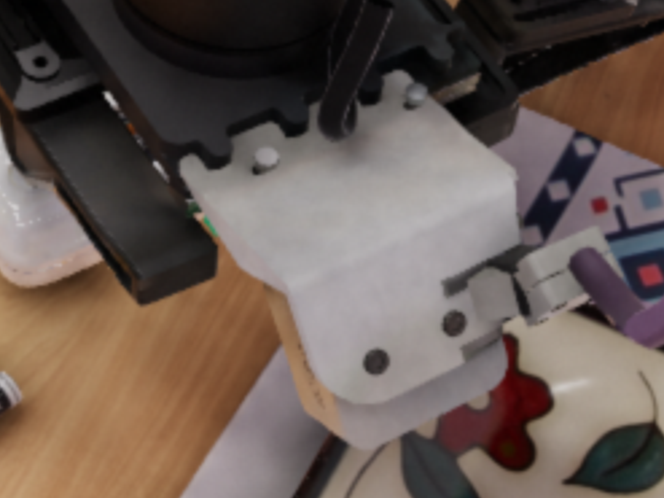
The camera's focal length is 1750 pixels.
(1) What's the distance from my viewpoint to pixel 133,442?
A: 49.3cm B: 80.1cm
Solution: A
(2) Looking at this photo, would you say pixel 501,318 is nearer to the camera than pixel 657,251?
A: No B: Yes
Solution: B
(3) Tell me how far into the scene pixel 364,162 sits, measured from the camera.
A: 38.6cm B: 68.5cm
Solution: A
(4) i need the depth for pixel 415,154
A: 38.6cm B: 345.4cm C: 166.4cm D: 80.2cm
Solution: A
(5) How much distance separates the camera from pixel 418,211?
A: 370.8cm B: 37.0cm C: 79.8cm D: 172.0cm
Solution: B
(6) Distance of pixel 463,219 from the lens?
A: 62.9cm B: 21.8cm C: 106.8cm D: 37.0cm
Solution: D
